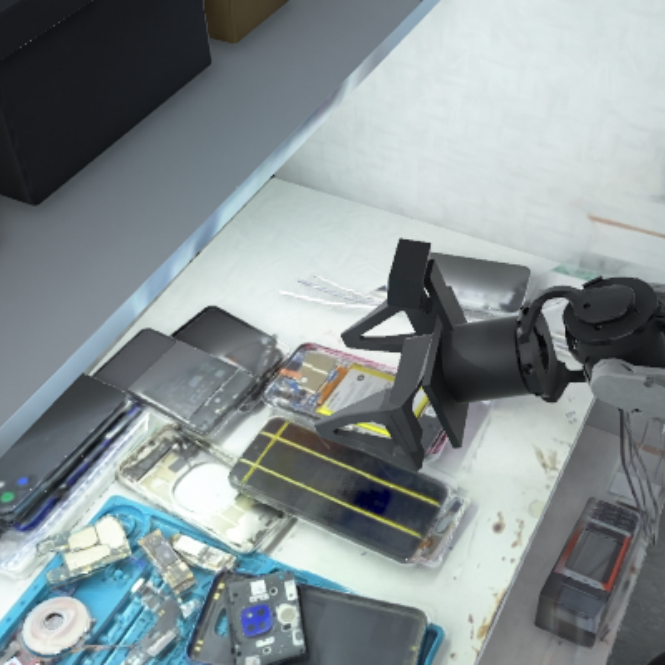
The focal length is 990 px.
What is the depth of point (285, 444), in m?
0.853
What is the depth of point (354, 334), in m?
0.779
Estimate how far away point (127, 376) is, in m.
0.910
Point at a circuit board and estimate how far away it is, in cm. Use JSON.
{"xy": [93, 552], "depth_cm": 79.0}
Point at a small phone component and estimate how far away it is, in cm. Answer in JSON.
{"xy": [201, 552], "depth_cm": 79.4}
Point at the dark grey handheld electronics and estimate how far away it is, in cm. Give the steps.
Location: (596, 549)
Edges: (558, 558), (619, 584)
Size in pixels = √((619 - 558)² + (584 - 558)²) = 66 px
Physical size ≈ 6.6 cm
Depth = focal length · physical size / size in pixels = 990 · 6.6 / 66 = 99.0 cm
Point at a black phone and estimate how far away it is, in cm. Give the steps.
Location: (361, 481)
Edges: (247, 446), (433, 528)
Size in pixels = √((433 - 247)² + (528 - 446)²) = 203 px
Physical size ≈ 17.4 cm
Depth = focal length · physical size / size in pixels = 990 · 17.4 / 203 = 84.9 cm
